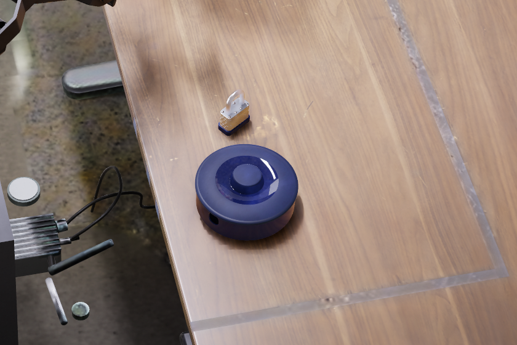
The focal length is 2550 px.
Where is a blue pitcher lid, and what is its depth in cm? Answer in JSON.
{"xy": [244, 193], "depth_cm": 386.4}
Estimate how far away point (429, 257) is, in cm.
385.6
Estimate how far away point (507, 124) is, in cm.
404.2
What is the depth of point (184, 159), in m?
3.973
